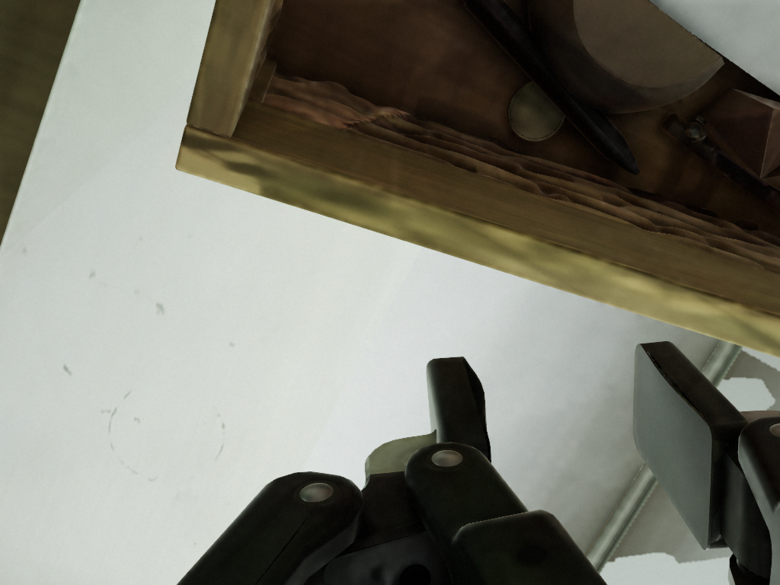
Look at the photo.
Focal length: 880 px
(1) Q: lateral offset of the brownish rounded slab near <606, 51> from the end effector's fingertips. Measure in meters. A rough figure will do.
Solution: Right 0.04 meters.
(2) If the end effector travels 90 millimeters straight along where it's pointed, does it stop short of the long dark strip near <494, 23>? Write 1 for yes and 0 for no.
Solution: 1
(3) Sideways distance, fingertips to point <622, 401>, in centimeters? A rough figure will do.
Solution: Right 14 centimeters.
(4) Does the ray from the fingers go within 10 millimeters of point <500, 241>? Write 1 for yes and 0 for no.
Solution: 0
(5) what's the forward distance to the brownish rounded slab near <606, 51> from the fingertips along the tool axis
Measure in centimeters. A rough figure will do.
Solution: Around 12 centimeters.
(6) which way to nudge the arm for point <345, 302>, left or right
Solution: Left.
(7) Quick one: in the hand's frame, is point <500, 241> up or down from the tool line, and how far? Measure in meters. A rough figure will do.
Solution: Up 0.02 meters.
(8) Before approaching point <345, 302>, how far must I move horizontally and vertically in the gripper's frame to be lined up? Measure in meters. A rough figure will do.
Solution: Left 0.04 meters; down 0.10 meters.
